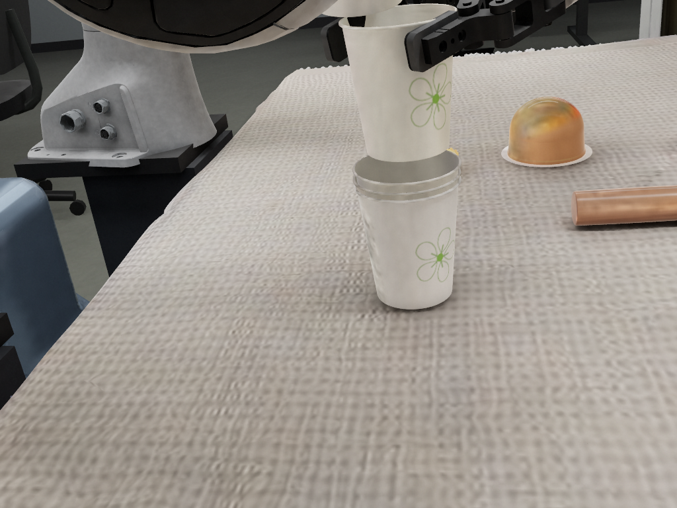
(1) Which of these is closer to the viewer: the white paper cup at (x=398, y=226) or the brown wooden stick at (x=658, y=209)?
Solution: The nearer to the camera, of the white paper cup at (x=398, y=226) and the brown wooden stick at (x=658, y=209), is the white paper cup.
(2) Distance of the white paper cup at (x=398, y=226) relative to the brown wooden stick at (x=658, y=209)?
Solution: The white paper cup at (x=398, y=226) lies at a distance from the brown wooden stick at (x=658, y=209) of about 0.23 metres.
(3) How far into the scene is the surface at (x=482, y=500), counting from the camera?
Solution: The range from the camera to the surface at (x=482, y=500) is 0.34 metres.
